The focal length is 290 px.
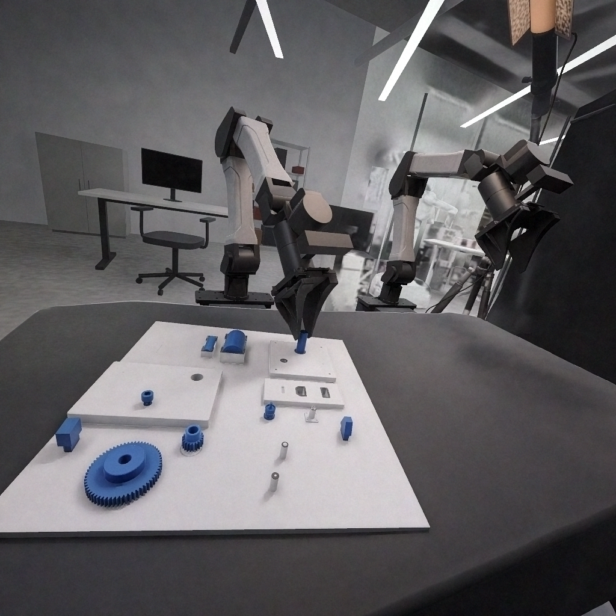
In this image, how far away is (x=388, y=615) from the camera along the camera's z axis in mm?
221

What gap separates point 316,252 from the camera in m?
0.450

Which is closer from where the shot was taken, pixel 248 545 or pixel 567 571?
pixel 248 545

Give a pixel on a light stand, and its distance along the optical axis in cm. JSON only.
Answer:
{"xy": [543, 17], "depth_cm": 57.6}

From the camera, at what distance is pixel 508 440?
430 mm

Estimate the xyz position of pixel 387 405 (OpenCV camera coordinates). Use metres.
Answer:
(0.126, 0.155, 0.458)

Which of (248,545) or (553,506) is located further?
(553,506)

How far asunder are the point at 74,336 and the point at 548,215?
2.976 feet

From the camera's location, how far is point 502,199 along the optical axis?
0.599 metres

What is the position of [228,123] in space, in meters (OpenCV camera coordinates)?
(-0.169, -0.390, 0.612)

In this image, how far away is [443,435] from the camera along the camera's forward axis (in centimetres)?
41.6

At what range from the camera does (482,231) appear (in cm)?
59.8

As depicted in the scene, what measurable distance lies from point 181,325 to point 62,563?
39.3 cm

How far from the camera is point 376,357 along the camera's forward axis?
604 millimetres

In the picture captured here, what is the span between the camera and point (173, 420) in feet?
1.100

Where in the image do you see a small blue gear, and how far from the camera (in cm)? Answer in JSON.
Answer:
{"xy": [190, 439], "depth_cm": 31.0}

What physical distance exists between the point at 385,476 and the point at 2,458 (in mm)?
389

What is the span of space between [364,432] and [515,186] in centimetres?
98.0
